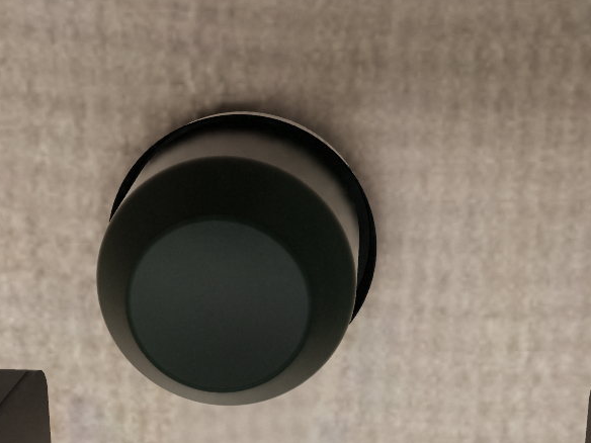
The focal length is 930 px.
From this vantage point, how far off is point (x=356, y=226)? around 11.2 inches
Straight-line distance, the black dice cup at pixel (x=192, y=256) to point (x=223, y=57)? around 3.3 inches
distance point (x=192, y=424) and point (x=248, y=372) around 3.5 inches
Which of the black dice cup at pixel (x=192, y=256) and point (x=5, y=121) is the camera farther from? point (x=5, y=121)
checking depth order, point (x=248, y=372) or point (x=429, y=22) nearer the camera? point (x=248, y=372)
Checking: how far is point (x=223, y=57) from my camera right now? around 11.3 inches
